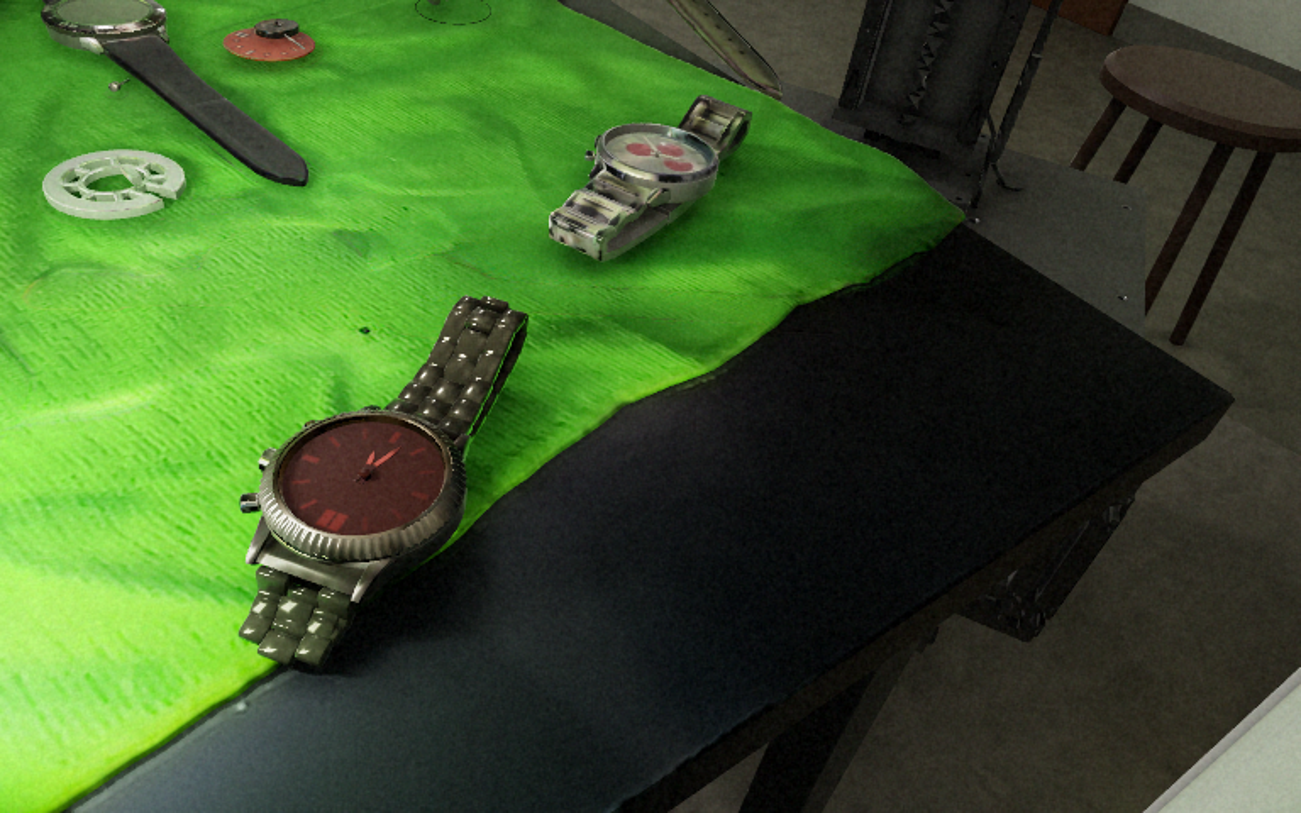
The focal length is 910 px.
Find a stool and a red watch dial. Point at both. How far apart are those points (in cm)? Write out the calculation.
Stool: at (1188, 94), depth ≈ 122.6 cm
Red watch dial: at (253, 46), depth ≈ 35.9 cm
Difference in the image plane ≈ 92.2 cm
Depth difference = 122.6 − 35.9 = 86.7 cm
Straight-line distance = √(difference in the image plane² + depth difference²) = √(92.2² + 86.7²) = 126.6 cm
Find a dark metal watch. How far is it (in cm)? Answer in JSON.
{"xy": [387, 495], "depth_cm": 17.8}
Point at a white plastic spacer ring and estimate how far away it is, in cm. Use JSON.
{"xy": [94, 205], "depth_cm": 26.2}
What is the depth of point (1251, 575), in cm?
115.2
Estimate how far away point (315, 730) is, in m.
0.161
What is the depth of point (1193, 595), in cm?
111.3
